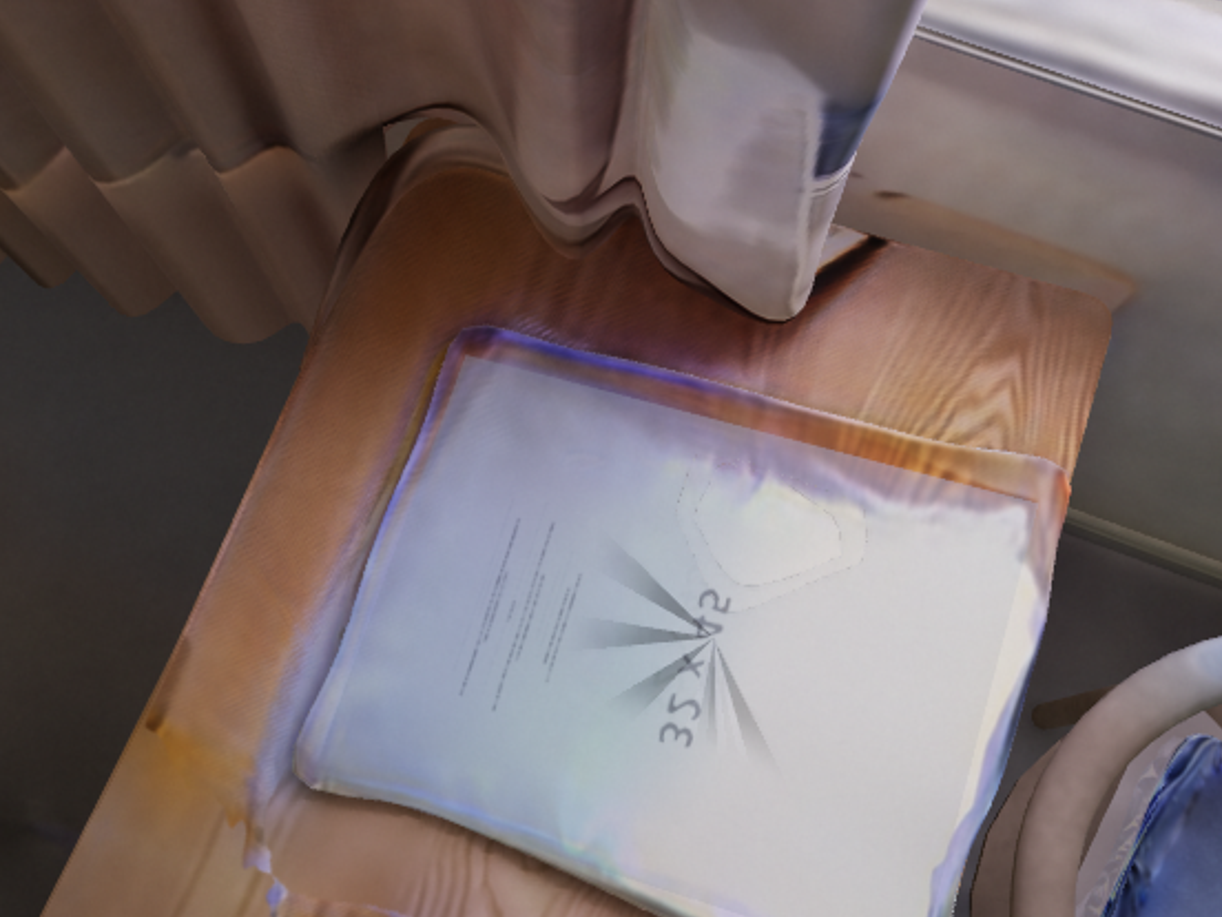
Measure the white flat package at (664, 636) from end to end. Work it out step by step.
Actual size: about 43.2 cm
Edge pixels: (394, 549), (978, 738)
Apparent size = sqrt((978 - 394)^2 + (738 - 549)^2) = 614 px
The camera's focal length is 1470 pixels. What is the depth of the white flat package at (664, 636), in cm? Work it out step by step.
Distance = focal length * actual size / apparent size = 1470 * 43.2 / 614 = 103.4 cm
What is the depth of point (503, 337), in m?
1.117
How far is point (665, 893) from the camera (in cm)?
100.3
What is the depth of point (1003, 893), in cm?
130.7
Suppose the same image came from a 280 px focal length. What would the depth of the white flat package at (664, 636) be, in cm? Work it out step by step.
Distance = focal length * actual size / apparent size = 280 * 43.2 / 614 = 19.7 cm
